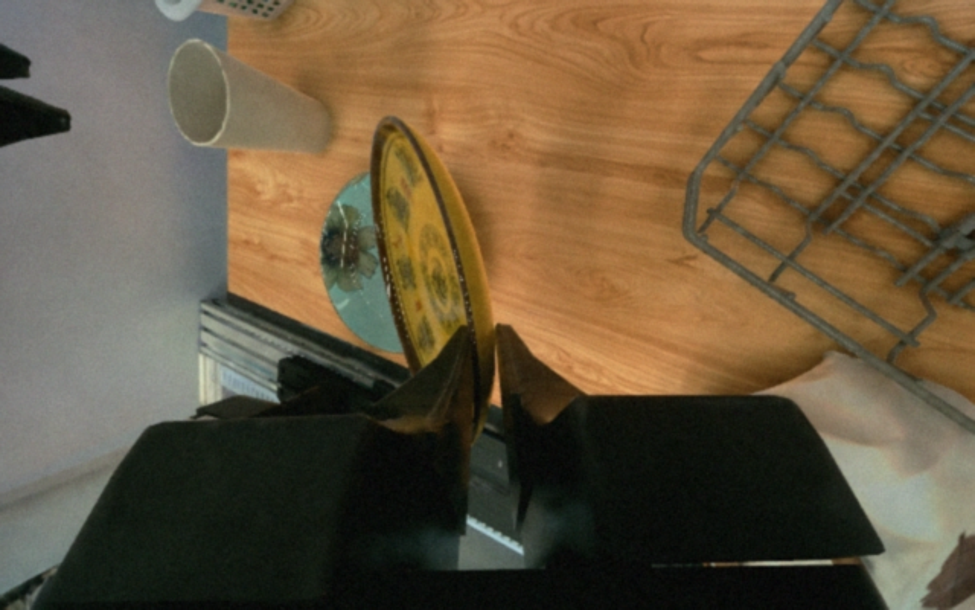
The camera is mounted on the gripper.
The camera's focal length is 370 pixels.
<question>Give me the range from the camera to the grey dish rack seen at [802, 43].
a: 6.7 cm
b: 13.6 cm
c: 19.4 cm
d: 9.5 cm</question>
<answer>c</answer>
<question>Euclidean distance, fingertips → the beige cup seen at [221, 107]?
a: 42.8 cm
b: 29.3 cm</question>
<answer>a</answer>
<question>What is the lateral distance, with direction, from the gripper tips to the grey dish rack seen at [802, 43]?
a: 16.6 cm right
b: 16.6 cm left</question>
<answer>a</answer>
